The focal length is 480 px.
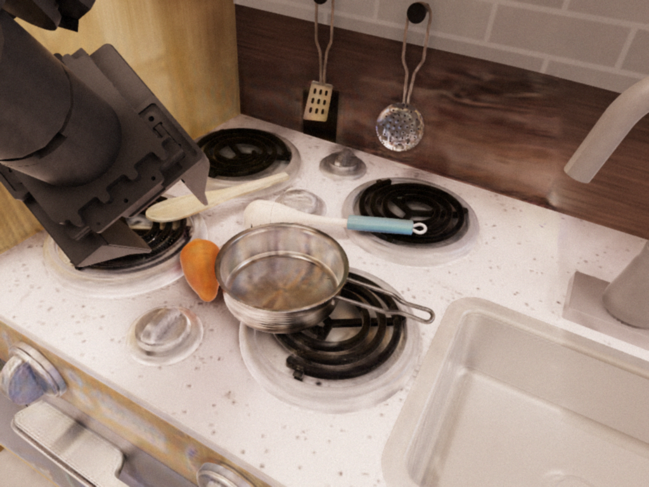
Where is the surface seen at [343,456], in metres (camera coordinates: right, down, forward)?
(0.012, 0.129, 0.291)

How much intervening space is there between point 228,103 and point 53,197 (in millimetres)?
380

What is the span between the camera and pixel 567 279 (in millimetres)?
428

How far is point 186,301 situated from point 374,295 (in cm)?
14.9

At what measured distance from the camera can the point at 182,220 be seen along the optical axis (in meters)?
0.43

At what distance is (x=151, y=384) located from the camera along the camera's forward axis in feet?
1.05

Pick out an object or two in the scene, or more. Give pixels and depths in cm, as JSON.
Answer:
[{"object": "stove knob", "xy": [154, 328], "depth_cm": 33.2}, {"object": "orange carrot", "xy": [201, 254], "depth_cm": 37.7}, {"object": "metal skimmer", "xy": [404, 141], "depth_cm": 53.3}, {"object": "wooden spoon", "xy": [154, 214], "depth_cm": 42.6}, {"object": "control knob", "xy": [28, 383], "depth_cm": 38.2}, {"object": "kitchen utensil", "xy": [253, 211], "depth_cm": 44.3}]

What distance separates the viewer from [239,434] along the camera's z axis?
0.979 feet

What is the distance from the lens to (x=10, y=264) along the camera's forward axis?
401mm

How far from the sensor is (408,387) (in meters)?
0.33

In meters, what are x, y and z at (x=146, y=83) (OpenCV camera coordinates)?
(-0.178, -0.160, 0.483)

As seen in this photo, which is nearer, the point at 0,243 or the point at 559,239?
the point at 0,243

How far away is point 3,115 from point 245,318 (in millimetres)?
191

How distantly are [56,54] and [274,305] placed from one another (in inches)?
8.31

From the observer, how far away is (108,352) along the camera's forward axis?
339 mm

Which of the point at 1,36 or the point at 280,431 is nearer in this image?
the point at 1,36

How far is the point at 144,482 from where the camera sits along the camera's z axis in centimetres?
43.5

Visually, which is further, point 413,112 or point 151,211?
point 413,112
